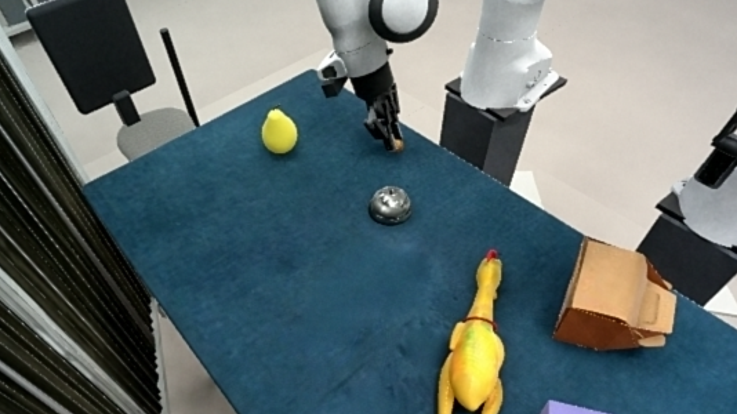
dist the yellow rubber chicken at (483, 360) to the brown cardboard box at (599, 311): 163 mm
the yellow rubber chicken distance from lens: 613 mm
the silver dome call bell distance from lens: 832 mm
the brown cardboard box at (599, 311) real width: 146 mm
